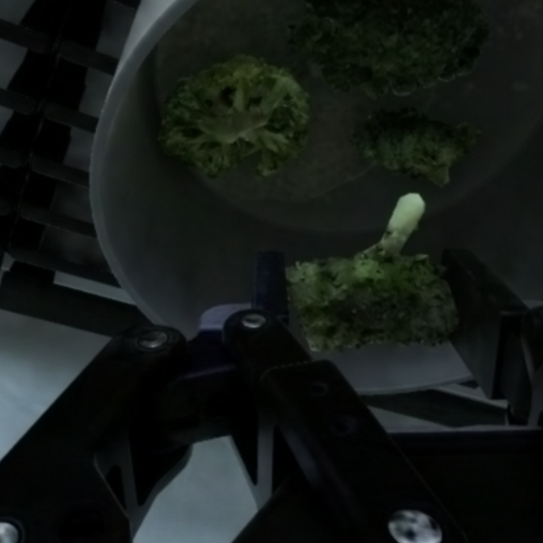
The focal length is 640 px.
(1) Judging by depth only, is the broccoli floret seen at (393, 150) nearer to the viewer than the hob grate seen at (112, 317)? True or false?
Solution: true
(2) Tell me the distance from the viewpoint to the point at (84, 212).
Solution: approx. 42.8 cm
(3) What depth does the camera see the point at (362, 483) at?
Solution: approx. 7.9 cm
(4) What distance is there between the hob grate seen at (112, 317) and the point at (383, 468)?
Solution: approx. 34.9 cm
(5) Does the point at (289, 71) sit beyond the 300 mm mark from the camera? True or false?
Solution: false
